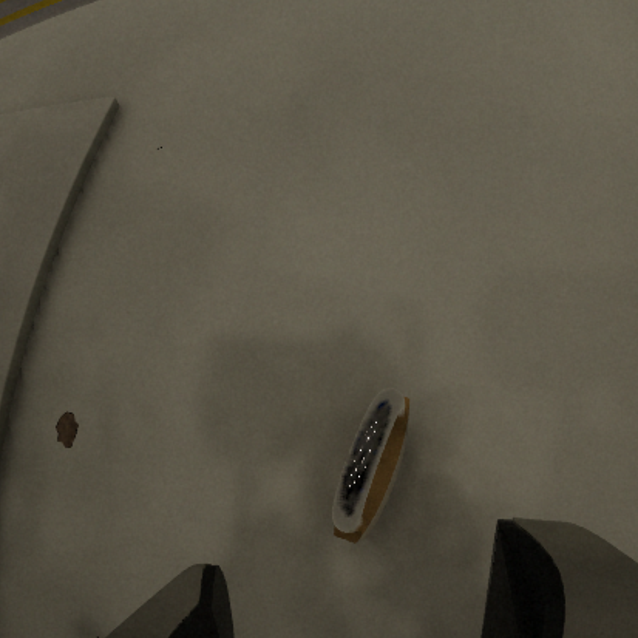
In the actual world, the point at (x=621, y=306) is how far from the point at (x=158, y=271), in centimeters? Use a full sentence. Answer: The distance of the point at (x=621, y=306) from the point at (x=158, y=271) is about 19 cm.
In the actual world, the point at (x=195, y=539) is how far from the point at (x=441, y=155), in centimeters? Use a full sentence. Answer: The distance of the point at (x=195, y=539) from the point at (x=441, y=155) is about 19 cm.
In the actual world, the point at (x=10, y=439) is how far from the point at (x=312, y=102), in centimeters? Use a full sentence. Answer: The distance of the point at (x=10, y=439) from the point at (x=312, y=102) is about 22 cm.
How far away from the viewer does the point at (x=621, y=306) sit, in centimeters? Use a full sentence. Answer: From the lens, the point at (x=621, y=306) is about 17 cm away.
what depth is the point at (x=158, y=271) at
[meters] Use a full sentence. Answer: In camera coordinates, the point at (x=158, y=271) has a depth of 0.21 m.
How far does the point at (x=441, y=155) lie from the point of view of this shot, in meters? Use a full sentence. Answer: In this image, the depth of the point at (x=441, y=155) is roughly 0.22 m.
